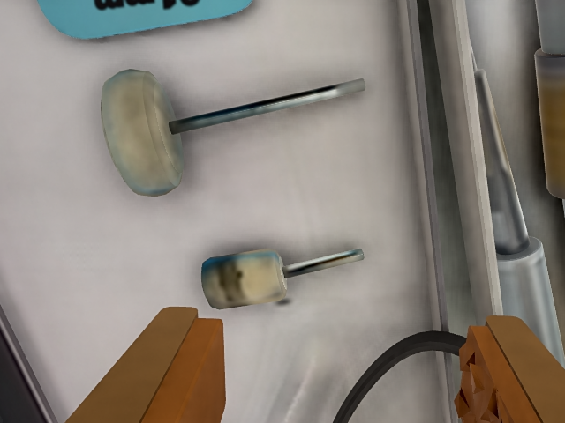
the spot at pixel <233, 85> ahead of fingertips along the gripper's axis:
2 in
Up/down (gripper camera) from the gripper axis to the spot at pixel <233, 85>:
up
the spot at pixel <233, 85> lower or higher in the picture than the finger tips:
higher
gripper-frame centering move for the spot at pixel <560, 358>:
2 in right, 1 in down
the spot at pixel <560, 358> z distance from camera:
4 in
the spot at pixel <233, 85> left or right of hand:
left
